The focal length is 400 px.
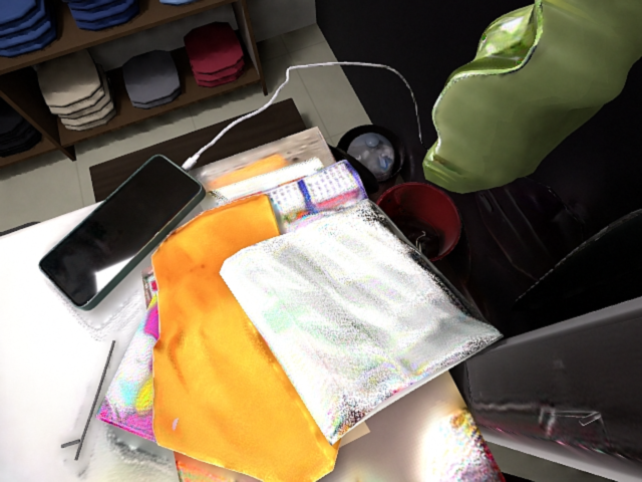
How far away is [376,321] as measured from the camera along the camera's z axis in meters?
0.341

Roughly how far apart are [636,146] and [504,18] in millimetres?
500

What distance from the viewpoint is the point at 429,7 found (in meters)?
1.124

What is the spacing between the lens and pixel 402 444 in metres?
0.321

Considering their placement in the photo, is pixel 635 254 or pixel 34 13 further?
pixel 34 13

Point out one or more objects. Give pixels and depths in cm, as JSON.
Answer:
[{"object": "red round container", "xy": [439, 212], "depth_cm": 151.7}, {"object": "thin dark rods", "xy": [104, 372], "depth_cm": 35.5}, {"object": "light grey folded cloth", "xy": [345, 292], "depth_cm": 34.9}, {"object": "multicoloured notebook", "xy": [126, 383], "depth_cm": 34.2}, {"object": "black phone", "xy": [109, 249], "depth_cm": 38.7}, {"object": "green plastic bag", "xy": [512, 102], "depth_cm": 38.3}]

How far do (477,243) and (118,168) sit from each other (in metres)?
1.488

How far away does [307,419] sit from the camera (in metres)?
0.320

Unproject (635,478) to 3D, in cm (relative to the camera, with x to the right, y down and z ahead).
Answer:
(14.3, 10.8, 18.1)

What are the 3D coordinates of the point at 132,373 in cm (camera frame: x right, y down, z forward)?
(-16.3, 11.4, 34.5)

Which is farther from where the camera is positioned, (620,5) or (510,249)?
(510,249)

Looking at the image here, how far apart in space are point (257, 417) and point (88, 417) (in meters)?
0.148

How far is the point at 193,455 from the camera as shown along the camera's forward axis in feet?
1.037

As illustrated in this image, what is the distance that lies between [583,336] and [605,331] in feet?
0.050

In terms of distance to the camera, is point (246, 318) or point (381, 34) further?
point (381, 34)

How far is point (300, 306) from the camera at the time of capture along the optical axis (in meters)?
0.329

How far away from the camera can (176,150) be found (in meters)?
1.736

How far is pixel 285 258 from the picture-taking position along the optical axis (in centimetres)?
34.9
